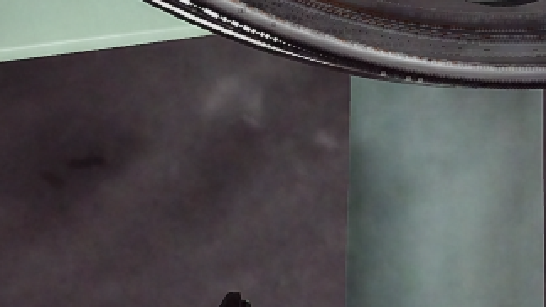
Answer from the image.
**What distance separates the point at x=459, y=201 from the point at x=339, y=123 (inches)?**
approximately 5.2 in

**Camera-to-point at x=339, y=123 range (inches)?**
approximately 9.9 in

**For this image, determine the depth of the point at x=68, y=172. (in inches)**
approximately 9.2 in

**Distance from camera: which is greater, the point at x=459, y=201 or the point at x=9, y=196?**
the point at x=9, y=196

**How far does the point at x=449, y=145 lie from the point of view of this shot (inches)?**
approximately 4.7 in

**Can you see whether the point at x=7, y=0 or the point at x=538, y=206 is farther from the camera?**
the point at x=7, y=0

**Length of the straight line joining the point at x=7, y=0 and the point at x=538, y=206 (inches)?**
approximately 3.6 in

